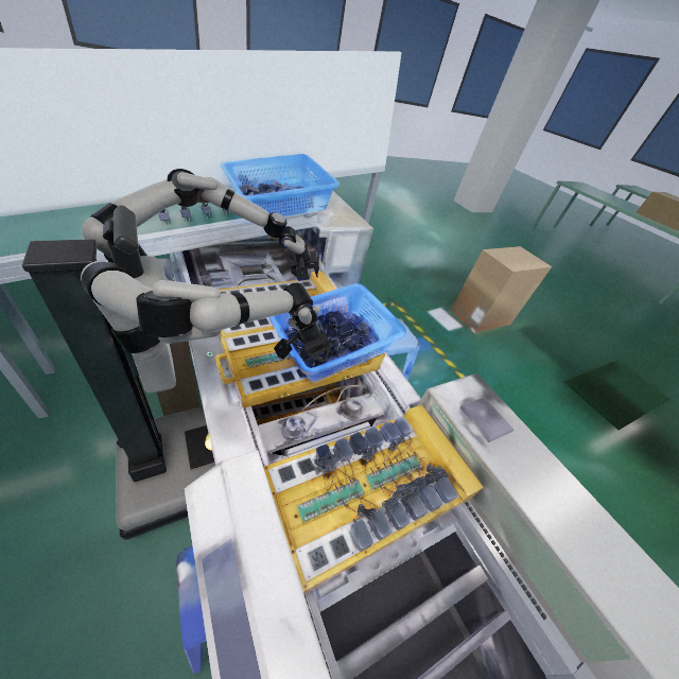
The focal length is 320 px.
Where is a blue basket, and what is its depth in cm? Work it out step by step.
Pixel: (359, 337)
Endpoints: (327, 291), (357, 364)
Apparent span = √((357 - 327)² + (364 - 291)²) = 79 px
Real span ≈ 31.7 cm
Depth = focal length · real span / apparent span = 320 · 31.7 / 79 = 128.4 cm
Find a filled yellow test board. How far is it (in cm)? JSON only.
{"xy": [319, 495], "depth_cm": 86.7}
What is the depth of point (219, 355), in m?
1.149
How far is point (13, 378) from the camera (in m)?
1.461
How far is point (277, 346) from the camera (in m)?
0.894
